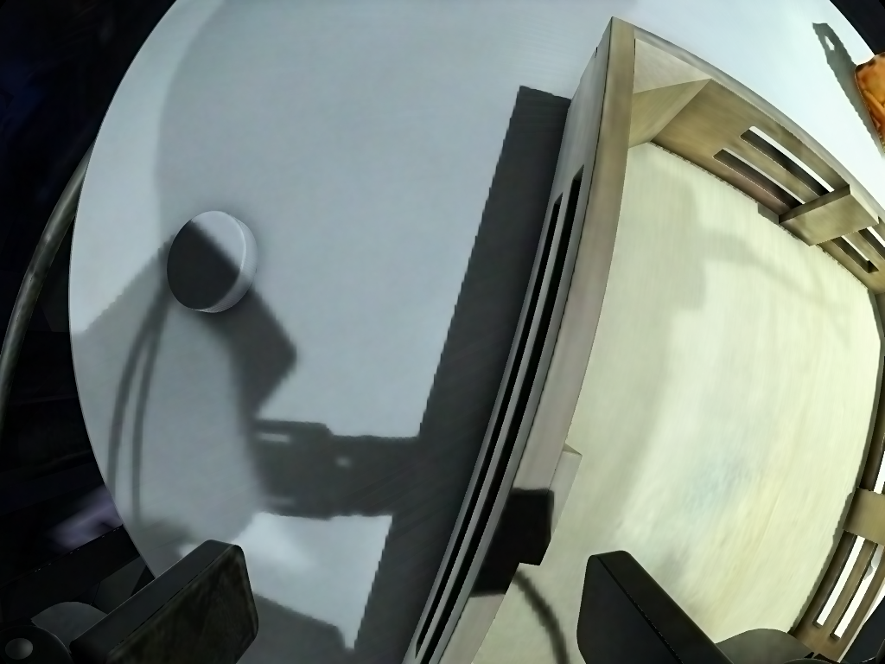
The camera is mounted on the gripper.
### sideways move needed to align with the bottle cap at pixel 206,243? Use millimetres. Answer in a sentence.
Laterally, the bottle cap at pixel 206,243 lies away from the gripper tips by 87 mm to the left.

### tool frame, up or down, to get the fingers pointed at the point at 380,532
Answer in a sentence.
For pointing at the point at 380,532, the required vertical shift in the gripper's own frame is down.

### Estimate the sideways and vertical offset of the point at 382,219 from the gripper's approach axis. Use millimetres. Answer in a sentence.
To center the point at 382,219 on the tool axis, the gripper moves 17 mm to the left and 96 mm up.

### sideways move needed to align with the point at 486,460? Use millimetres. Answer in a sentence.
Laterally, the point at 486,460 lies away from the gripper tips by 20 mm to the right.

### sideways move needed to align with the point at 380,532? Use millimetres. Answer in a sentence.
Laterally, the point at 380,532 lies away from the gripper tips by 19 mm to the left.

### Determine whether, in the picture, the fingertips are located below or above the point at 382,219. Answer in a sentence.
The fingertips appear below the point at 382,219 in the picture.

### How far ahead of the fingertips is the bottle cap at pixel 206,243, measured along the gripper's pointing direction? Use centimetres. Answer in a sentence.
The gripper's remaining advance to be level with the bottle cap at pixel 206,243 is 6.2 cm.

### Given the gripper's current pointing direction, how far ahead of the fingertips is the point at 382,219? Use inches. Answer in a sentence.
The approach-axis offset between the TCP and the point at 382,219 is 2.9 in.

